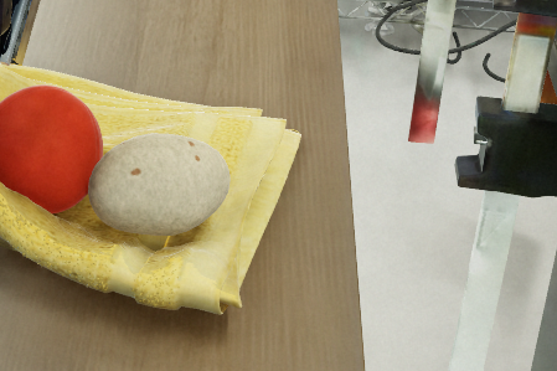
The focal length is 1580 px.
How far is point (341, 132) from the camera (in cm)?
77.8
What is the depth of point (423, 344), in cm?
175.4
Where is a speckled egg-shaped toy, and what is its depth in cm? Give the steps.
Position in the image: (124, 185)
Edges: (90, 176), (228, 192)
Apparent span = sqrt((228 - 90)^2 + (192 - 176)^2) = 139 px
True span ≈ 5.7 cm
Distance from the camera = focal length * true span / apparent span = 1580 * 5.7 / 139 = 64.8 cm
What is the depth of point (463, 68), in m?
2.321
